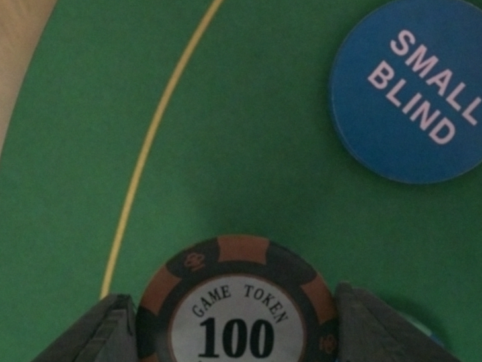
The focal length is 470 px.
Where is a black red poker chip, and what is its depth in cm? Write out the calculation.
Location: (264, 355)
Endpoints: (135, 331), (339, 331)
Span in pixels = 339 - 135 = 204 px
Physical span ~ 3.9 cm
Distance from the camera = focal length * physical span / span in pixels = 470 * 3.9 / 204 = 9.0 cm
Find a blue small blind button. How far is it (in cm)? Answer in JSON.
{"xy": [458, 85], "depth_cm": 12.0}
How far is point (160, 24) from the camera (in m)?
0.123
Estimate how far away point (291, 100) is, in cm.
12.5
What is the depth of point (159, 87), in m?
0.125
